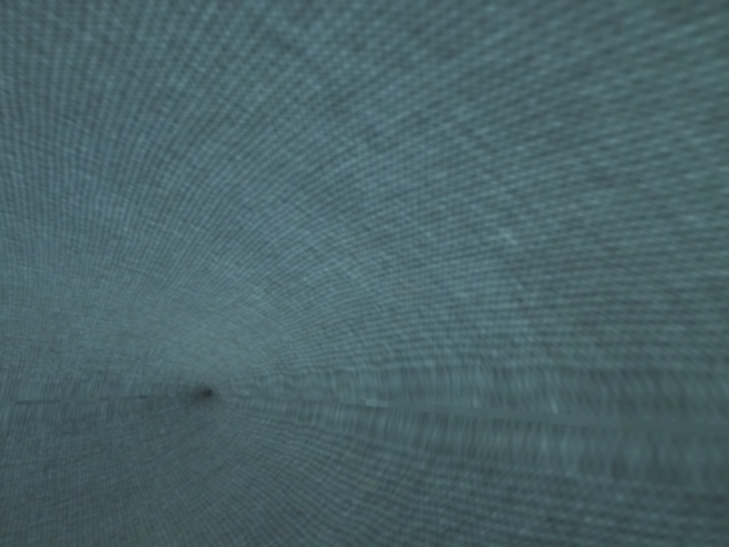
Prompt: Find the depth of the surface at (451, 169).
1. 0.113 meters
2. 0.078 meters
3. 0.054 meters
4. 0.164 meters
Response: 2.

Prompt: Q: distance between the surface at (112, 479) and the surface at (31, 396)?
1. 0.084 meters
2. 0.059 meters
Response: 1.

Prompt: Checking: how far is the surface at (614, 479) from my camera right now?
1. 0.075 meters
2. 0.051 meters
3. 0.166 meters
4. 0.112 meters
Response: 1.

Prompt: Compute the depth of the surface at (196, 498) in camera coordinates.
1. 0.671 meters
2. 0.291 meters
3. 0.442 meters
4. 0.192 meters
Response: 4.

